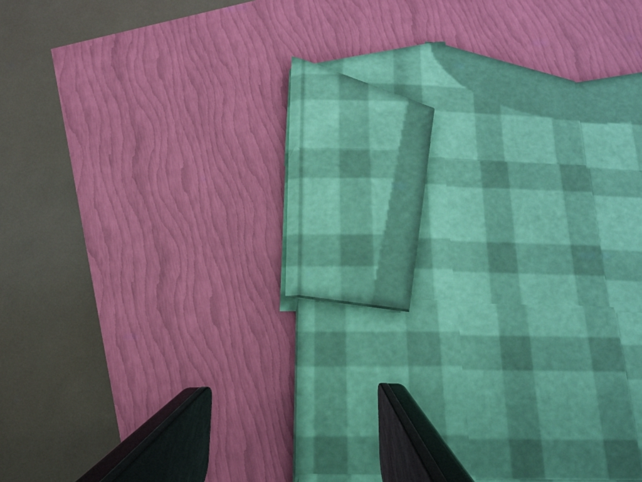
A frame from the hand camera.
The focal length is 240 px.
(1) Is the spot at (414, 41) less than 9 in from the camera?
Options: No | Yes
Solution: Yes
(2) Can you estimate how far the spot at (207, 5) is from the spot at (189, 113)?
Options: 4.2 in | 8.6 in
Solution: 8.6 in
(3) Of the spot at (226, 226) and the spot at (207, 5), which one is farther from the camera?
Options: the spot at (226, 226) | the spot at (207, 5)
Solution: the spot at (207, 5)
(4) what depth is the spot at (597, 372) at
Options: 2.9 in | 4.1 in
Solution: 4.1 in
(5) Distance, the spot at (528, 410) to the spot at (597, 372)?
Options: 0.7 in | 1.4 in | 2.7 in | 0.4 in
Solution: 1.4 in
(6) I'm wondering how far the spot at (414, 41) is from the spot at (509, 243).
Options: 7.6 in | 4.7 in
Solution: 4.7 in
